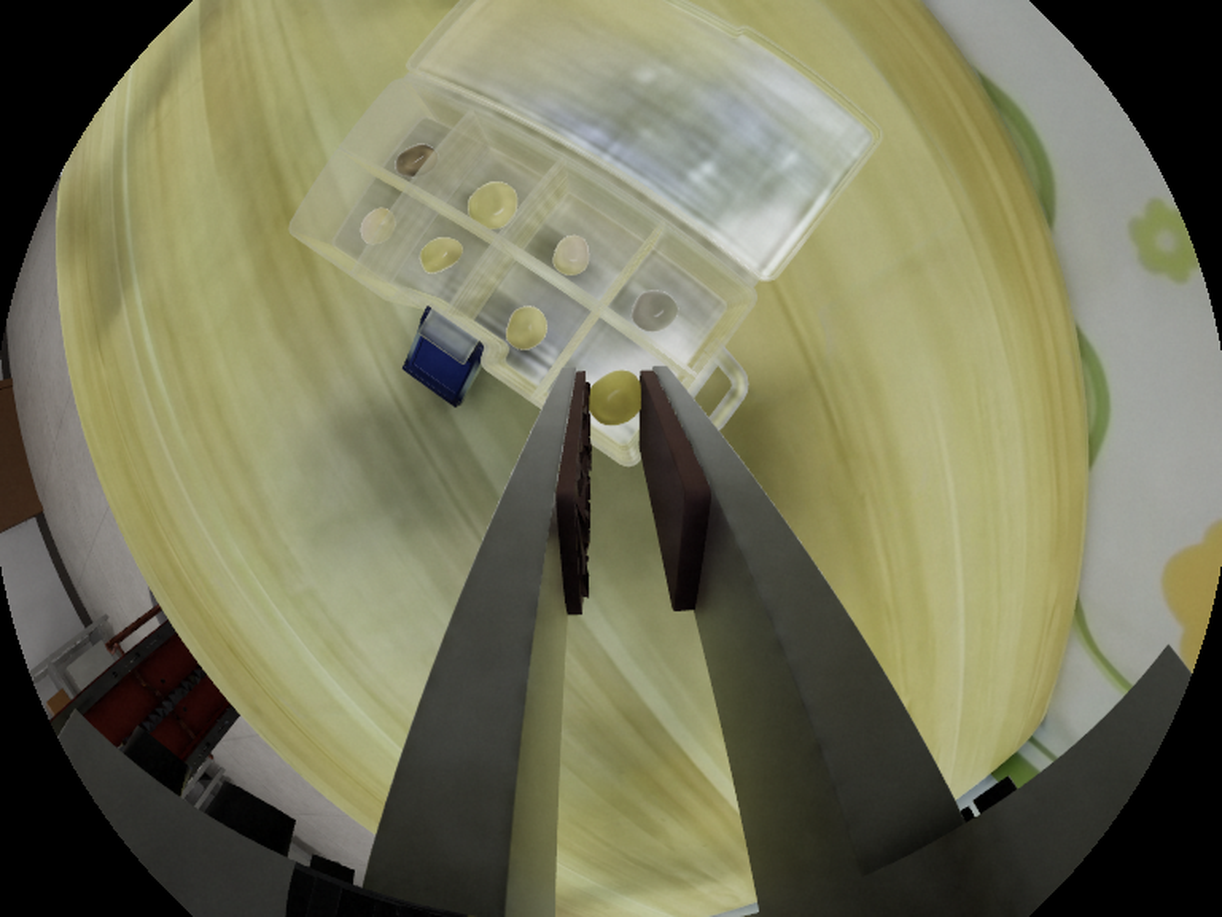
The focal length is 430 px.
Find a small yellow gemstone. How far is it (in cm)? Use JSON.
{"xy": [608, 395], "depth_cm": 9.1}
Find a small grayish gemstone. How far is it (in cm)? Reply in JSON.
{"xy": [659, 309], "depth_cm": 12.4}
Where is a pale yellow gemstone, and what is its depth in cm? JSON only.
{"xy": [521, 328], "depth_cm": 12.6}
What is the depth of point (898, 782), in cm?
1.5
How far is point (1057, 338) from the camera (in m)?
0.139
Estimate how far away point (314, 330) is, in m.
0.131
